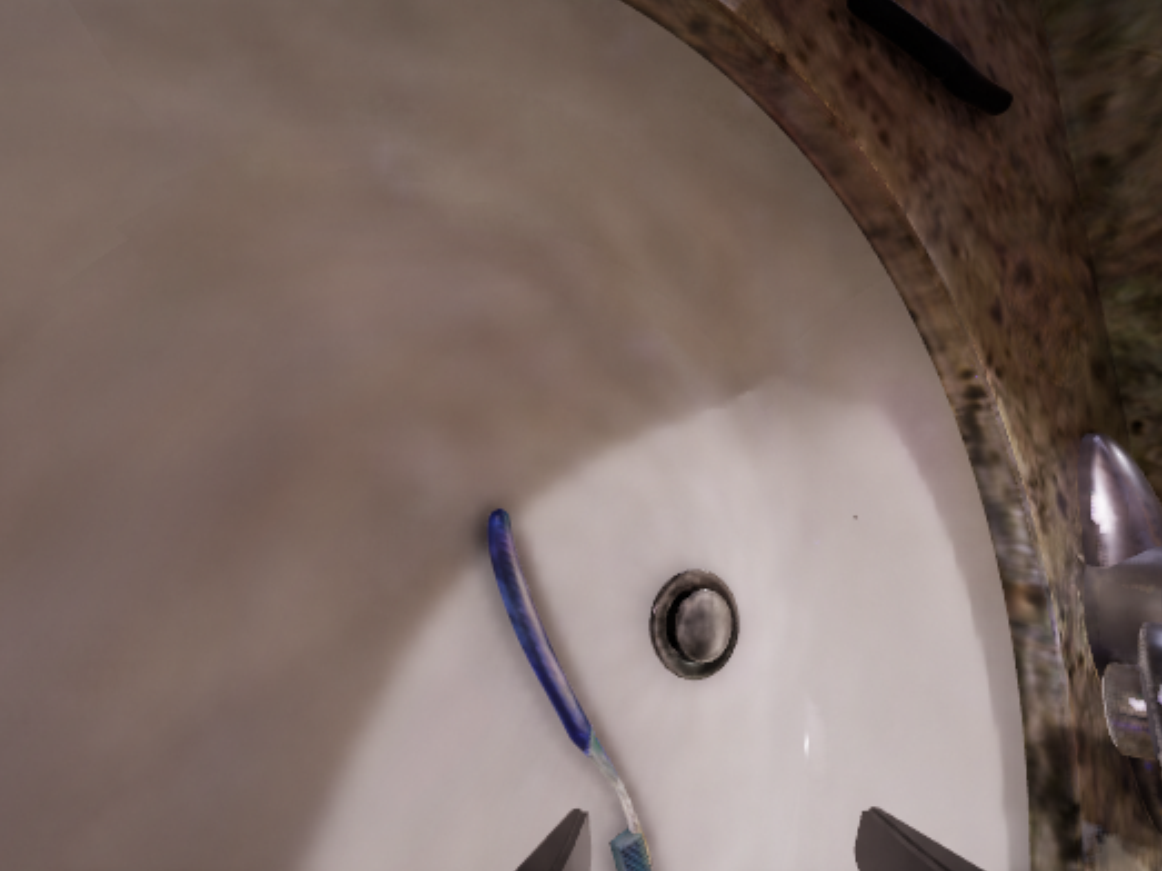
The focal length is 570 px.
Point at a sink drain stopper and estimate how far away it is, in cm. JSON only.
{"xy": [694, 623], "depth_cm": 29.9}
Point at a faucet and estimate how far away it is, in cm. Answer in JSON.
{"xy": [1156, 618], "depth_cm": 20.6}
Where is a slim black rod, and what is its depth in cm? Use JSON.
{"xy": [885, 18], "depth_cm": 21.1}
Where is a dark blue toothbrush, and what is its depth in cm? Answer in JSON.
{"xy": [543, 656], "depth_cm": 23.6}
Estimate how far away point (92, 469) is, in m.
0.15
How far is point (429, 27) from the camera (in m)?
0.17
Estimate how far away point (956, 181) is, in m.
0.23
